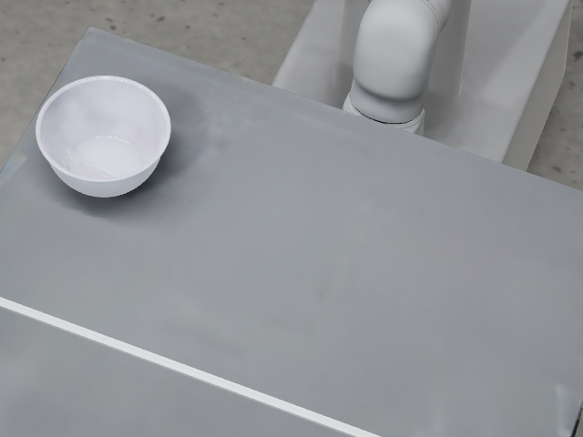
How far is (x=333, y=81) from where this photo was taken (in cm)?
260.7

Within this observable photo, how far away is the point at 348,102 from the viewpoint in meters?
2.001

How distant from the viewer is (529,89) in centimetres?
268.8

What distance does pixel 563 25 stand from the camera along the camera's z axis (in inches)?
110.12

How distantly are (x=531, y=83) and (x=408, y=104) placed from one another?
0.767 meters

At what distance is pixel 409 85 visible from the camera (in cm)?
192.5

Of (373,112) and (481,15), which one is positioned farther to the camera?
(481,15)

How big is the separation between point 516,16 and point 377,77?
2.898 ft

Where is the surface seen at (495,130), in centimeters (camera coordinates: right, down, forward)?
(28.5, -12.3, 264.3)

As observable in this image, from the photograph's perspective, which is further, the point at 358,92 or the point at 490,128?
the point at 490,128

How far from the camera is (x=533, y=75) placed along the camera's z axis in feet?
8.863

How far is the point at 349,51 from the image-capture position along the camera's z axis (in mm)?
2498

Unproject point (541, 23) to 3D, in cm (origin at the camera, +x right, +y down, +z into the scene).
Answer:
(36.5, -28.5, 275.6)

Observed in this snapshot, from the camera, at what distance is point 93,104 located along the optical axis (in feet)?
6.078

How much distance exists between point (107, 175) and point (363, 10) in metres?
0.669

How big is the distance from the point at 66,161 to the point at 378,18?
341 millimetres
